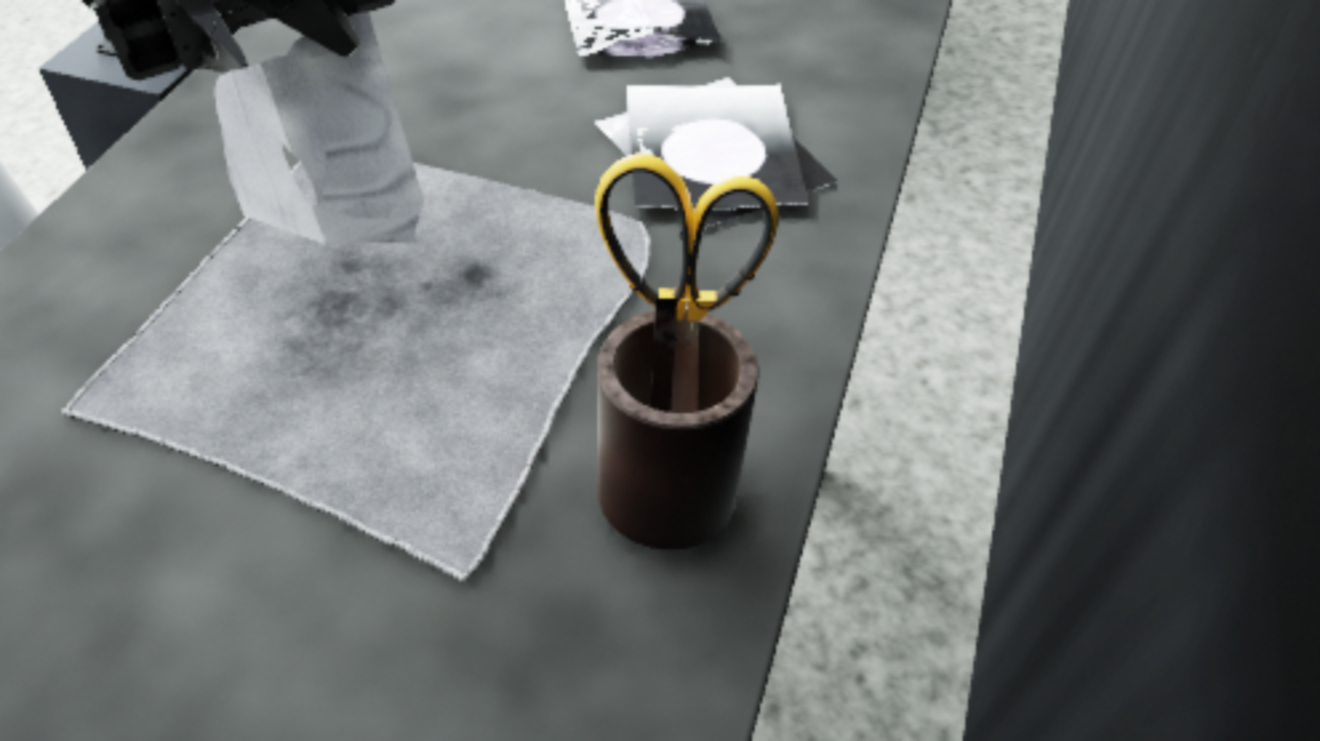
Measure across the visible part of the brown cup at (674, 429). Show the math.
Real size ≈ 7.7 cm
Endpoints: (597, 429), (749, 429)
Size in pixels = 749 - 597 = 152 px
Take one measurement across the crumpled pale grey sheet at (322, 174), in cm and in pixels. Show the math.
Real size ≈ 10.4 cm
Endpoints: (287, 53), (342, 241)
Size in pixels = √((342 - 287)² + (241 - 53)²) = 196 px
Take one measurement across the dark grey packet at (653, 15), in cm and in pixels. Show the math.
Real size ≈ 12.8 cm
Endpoints: (571, 23), (709, 11)
Size in pixels = √((709 - 571)² + (23 - 11)²) = 139 px
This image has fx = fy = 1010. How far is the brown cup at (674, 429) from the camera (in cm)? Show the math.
Depth = focal length · real size / size in pixels = 1010 · 7.7 / 152 = 51.2 cm
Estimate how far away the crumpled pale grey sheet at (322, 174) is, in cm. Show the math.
Depth = focal length · real size / size in pixels = 1010 · 10.4 / 196 = 53.6 cm
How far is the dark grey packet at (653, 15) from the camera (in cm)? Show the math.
Depth = focal length · real size / size in pixels = 1010 · 12.8 / 139 = 93.0 cm
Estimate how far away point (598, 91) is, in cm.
87.2
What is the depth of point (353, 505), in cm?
59.8
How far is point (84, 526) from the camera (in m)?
0.602
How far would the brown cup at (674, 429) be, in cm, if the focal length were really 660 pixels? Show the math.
Depth = focal length · real size / size in pixels = 660 · 7.7 / 152 = 33.4 cm
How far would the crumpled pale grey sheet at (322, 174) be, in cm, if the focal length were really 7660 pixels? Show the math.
Depth = focal length · real size / size in pixels = 7660 · 10.4 / 196 = 406.4 cm
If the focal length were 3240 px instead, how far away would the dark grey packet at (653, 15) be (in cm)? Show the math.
Depth = focal length · real size / size in pixels = 3240 · 12.8 / 139 = 298.4 cm
